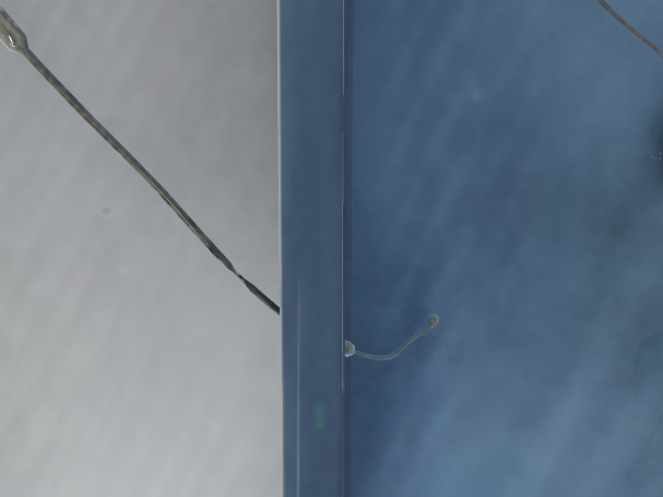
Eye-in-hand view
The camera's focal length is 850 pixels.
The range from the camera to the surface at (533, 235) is 16.5 centimeters.
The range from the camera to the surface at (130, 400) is 16.8 centimeters.
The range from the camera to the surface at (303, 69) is 7.5 centimeters.
